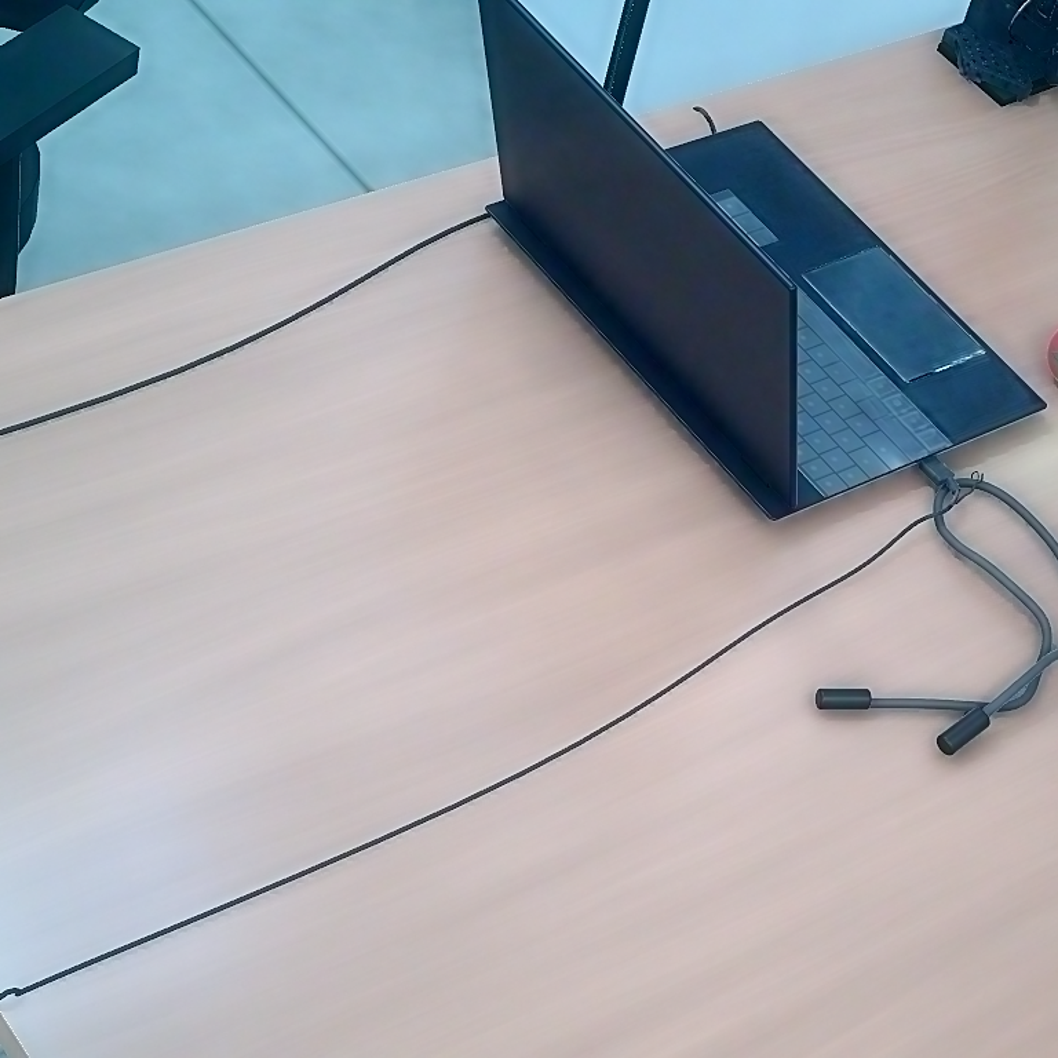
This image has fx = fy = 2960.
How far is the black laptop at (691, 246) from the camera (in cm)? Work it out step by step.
Real size ≈ 40.6 cm
Endpoints: (483, 40), (912, 465)
Size in the image = √((912 - 483)² + (465 - 40)²) = 604 px
Distance = focal length · real size / size in the image = 2960 · 40.6 / 604 = 199.0 cm
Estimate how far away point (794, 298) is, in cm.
176.5
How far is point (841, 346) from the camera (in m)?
2.08
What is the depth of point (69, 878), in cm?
164.8
